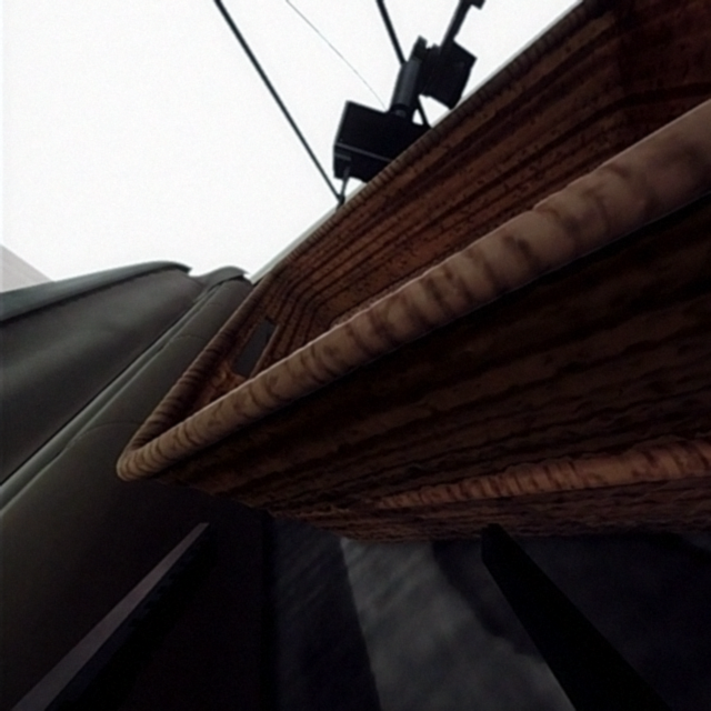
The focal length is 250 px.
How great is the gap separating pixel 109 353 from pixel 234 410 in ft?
1.36

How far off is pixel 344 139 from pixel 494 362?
40.4 cm

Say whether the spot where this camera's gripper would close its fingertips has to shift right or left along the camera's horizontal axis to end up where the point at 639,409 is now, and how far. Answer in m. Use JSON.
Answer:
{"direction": "right", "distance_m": 0.101}

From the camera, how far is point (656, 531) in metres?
0.16

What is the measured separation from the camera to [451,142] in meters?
0.25

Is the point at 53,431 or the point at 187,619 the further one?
the point at 53,431

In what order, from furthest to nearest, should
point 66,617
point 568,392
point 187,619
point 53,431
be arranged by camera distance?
1. point 53,431
2. point 187,619
3. point 66,617
4. point 568,392

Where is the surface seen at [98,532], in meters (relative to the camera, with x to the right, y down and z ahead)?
(-0.151, 0.104, 0.150)

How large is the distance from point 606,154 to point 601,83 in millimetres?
58

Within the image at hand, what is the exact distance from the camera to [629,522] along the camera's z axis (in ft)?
0.50

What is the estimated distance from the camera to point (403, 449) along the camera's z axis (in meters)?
0.11

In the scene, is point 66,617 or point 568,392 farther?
point 66,617

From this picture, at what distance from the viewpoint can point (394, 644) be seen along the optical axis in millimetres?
203

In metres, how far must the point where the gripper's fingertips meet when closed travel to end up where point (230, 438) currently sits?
0.06

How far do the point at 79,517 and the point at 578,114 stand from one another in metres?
0.49

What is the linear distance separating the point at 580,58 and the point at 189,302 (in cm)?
80.3

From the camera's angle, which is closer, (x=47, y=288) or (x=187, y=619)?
(x=187, y=619)

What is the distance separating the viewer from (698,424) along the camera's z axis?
0.306 ft

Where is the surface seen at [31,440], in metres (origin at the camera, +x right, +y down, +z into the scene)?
(-0.302, 0.079, 0.237)

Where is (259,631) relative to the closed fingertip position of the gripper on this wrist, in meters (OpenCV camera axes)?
(-0.084, 0.184, 0.140)

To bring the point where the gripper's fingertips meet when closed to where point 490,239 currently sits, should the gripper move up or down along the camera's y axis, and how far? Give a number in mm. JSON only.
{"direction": "up", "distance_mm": 90}

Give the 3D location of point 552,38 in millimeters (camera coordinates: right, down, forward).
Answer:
(160, -257, 206)

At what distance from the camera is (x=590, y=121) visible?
237mm

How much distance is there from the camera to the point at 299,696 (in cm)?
21.5

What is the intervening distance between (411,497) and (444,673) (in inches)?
5.74

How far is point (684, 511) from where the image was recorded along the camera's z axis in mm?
133

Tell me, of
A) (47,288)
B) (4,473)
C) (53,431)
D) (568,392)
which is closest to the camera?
(568,392)
